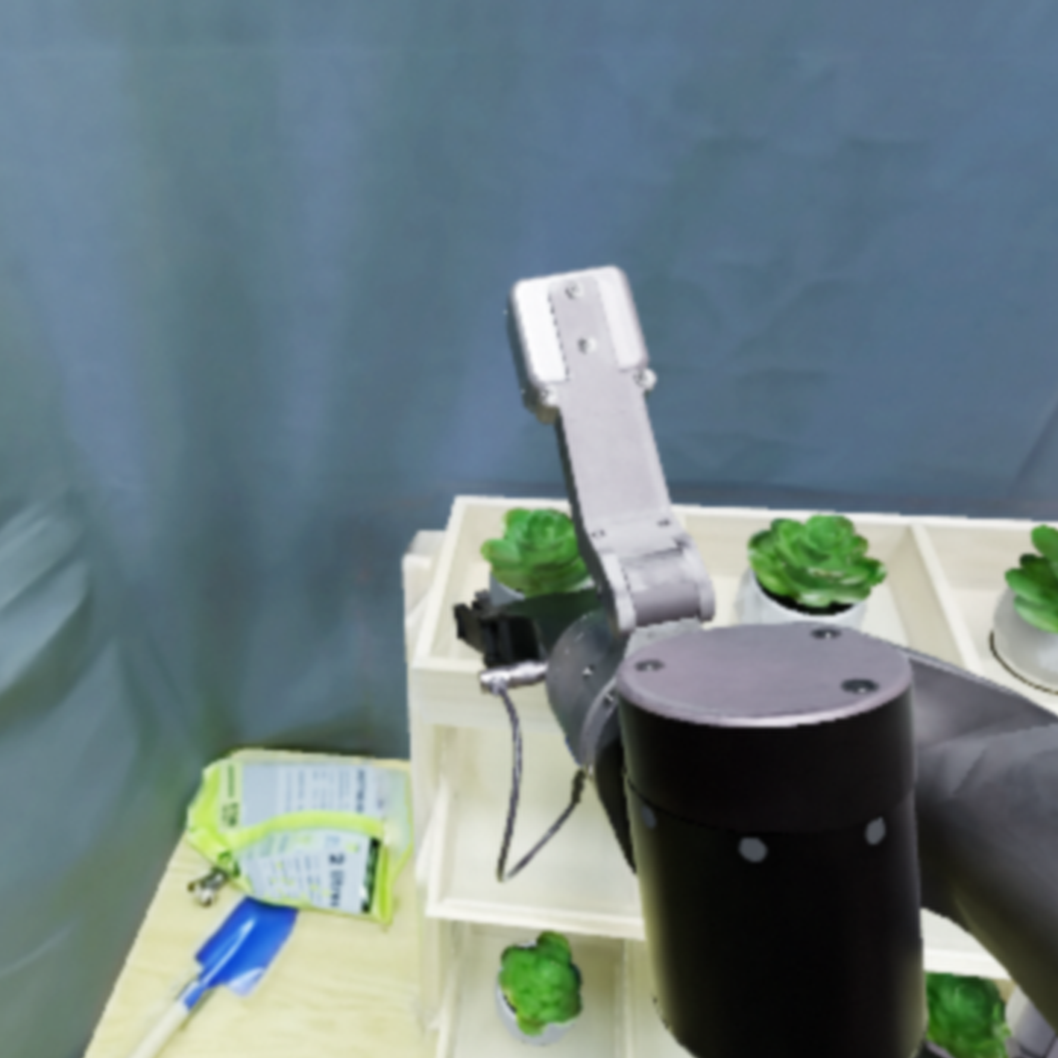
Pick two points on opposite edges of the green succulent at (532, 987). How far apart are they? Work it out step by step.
Physical size: about 6.0 cm
Edges: (495, 987), (580, 987)
Size in the image = 580 - 495 = 85 px
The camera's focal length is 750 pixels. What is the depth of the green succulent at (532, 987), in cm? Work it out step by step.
Distance from the camera = focal length * physical size / size in the image = 750 * 6.0 / 85 = 52.9 cm
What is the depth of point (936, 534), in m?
0.42
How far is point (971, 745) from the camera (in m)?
0.19
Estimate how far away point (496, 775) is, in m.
0.50
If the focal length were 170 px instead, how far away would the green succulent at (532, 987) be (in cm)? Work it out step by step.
Distance from the camera = focal length * physical size / size in the image = 170 * 6.0 / 85 = 12.0 cm
